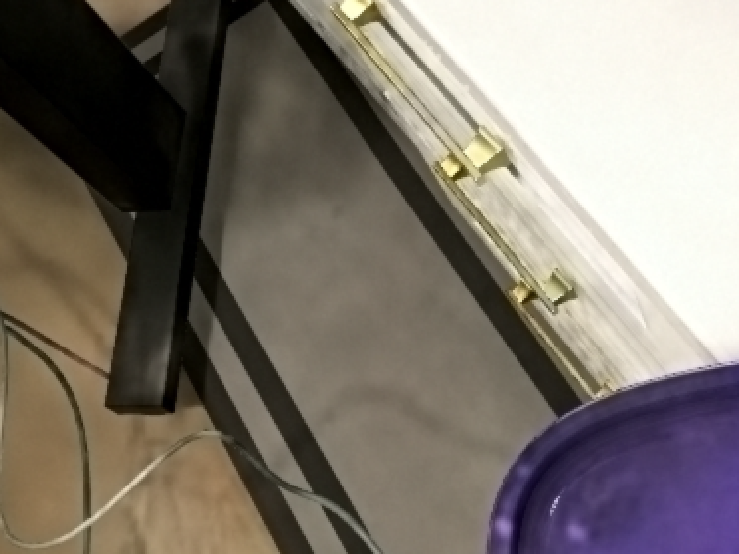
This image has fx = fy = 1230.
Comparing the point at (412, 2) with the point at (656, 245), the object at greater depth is the point at (412, 2).
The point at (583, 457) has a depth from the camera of 447 mm.
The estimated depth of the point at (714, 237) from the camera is 462 mm.
